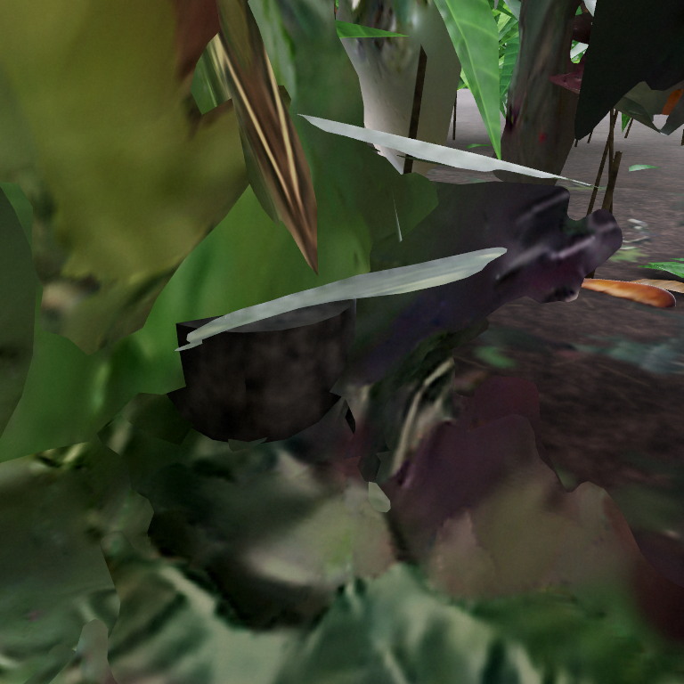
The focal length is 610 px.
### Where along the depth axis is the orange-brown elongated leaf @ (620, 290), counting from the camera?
Approx. 602 mm

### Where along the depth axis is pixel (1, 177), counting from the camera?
Approx. 122 mm

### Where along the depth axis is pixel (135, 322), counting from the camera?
Approx. 187 mm

